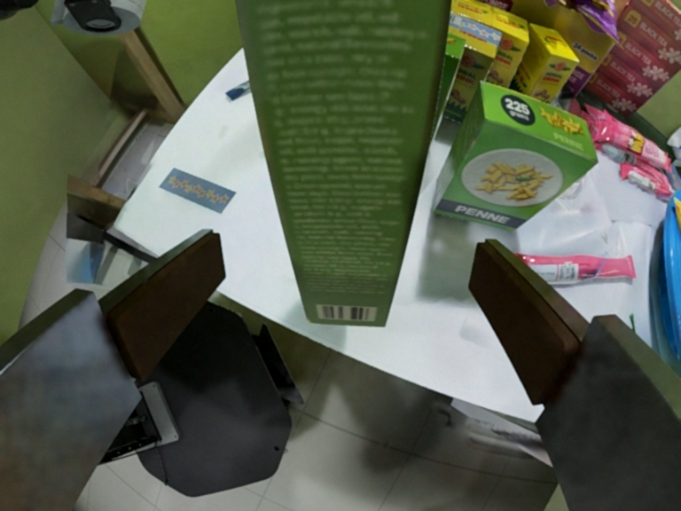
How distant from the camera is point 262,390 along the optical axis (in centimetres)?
64.3

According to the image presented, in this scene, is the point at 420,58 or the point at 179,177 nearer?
the point at 420,58

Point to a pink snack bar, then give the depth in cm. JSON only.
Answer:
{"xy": [624, 142], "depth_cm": 27.5}

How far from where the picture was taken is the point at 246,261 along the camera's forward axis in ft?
0.950

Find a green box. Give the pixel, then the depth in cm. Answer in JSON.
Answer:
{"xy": [334, 214], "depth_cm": 8.0}

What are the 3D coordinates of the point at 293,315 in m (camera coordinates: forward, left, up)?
(0.272, 0.044, -0.056)

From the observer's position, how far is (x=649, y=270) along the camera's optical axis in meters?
0.257

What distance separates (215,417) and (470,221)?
28.19 inches

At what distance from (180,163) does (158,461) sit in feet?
2.647

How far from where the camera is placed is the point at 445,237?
0.286 m

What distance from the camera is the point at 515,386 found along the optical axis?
240mm

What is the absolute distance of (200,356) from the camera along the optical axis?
0.671m

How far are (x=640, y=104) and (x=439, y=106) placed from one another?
467 mm

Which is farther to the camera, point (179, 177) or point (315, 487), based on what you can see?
point (315, 487)

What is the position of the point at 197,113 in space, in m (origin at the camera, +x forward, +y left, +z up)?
(0.354, 0.203, 0.200)

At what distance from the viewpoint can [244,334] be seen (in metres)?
0.683

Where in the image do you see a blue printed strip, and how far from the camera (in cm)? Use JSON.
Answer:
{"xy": [207, 197], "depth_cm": 31.1}

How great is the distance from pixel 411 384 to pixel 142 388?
2.752ft

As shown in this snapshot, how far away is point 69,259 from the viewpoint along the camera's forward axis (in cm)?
84.5

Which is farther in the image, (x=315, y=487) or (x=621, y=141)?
(x=315, y=487)
